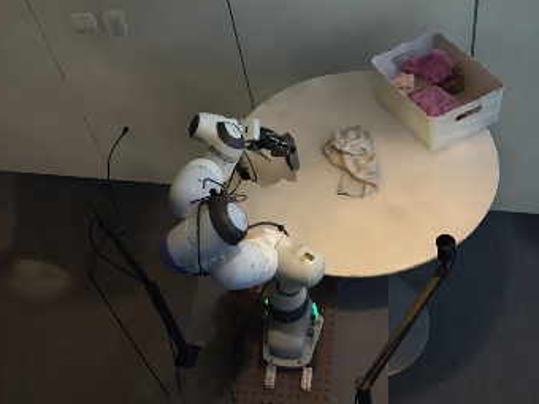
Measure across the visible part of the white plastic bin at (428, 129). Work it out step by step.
Physical size ≈ 41.6 cm
Edges: (396, 46), (479, 129)
Size in pixels = √((479 − 396)² + (129 − 46)²) = 117 px
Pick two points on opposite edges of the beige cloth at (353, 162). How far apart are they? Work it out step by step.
Physical size ≈ 13.8 cm
Edges: (337, 168), (377, 155)
Size in pixels = √((377 − 337)² + (168 − 155)²) = 42 px
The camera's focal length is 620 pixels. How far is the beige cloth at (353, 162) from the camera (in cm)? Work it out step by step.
Depth = focal length × physical size ÷ size in pixels = 620 × 13.8 ÷ 42 = 203.7 cm
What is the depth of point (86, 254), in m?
3.373
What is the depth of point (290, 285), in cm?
162.5
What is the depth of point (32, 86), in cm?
329.4
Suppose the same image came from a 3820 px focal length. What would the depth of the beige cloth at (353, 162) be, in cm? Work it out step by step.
Depth = focal length × physical size ÷ size in pixels = 3820 × 13.8 ÷ 42 = 1255.1 cm
